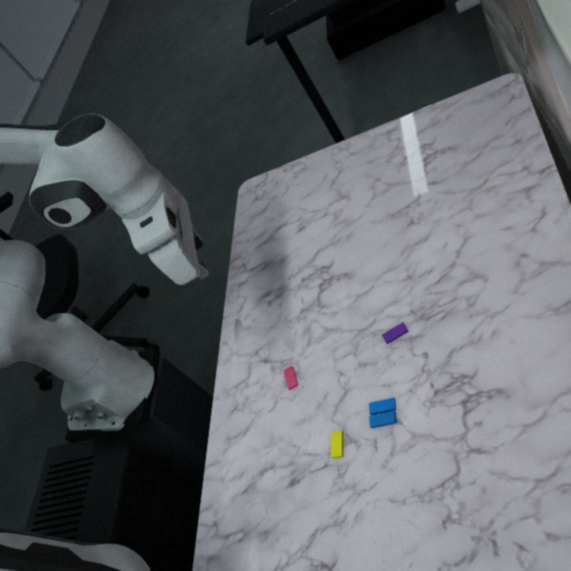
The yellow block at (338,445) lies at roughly 97.6 cm from the camera.
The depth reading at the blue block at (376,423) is 96.6 cm.
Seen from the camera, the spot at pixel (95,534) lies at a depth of 124.4 cm.
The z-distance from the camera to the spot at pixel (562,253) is 98.8 cm.
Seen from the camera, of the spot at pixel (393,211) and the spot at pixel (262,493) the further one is the spot at pixel (393,211).
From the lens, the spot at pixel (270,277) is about 130.1 cm away.
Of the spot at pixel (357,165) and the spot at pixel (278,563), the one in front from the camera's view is the spot at pixel (278,563).
